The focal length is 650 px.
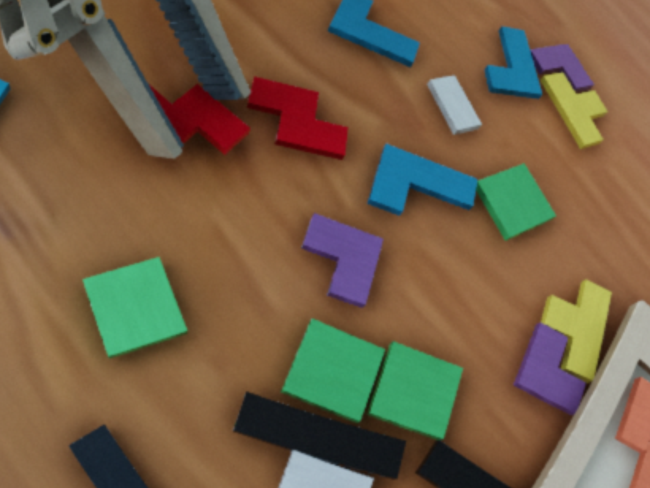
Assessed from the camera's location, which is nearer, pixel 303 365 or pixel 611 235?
pixel 303 365

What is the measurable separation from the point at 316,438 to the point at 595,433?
0.111 metres

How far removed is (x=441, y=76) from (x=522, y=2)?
9.2 centimetres

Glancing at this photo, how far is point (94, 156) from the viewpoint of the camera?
0.248m

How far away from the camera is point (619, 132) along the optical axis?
0.326 metres

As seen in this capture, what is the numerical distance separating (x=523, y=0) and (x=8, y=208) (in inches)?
11.80

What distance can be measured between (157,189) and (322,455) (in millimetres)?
118

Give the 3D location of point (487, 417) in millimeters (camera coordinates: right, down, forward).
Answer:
(62, 70, 245)

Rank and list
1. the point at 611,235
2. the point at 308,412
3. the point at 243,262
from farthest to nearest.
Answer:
the point at 611,235 > the point at 243,262 > the point at 308,412

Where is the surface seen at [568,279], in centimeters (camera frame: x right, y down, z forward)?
(10.9, 1.9, 28.0)

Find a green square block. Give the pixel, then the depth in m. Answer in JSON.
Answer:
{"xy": [137, 312], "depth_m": 0.224}

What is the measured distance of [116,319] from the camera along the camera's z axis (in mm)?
221

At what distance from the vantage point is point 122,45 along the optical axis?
20.8cm

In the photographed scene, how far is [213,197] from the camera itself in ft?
0.836

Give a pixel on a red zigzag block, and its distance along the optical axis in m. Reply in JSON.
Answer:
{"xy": [302, 116], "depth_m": 0.274}

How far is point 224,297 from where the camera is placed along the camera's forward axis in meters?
0.240

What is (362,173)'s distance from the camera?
0.276 m

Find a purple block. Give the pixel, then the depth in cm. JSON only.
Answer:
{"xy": [357, 281], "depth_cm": 25.0}

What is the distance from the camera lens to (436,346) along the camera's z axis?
0.253 m
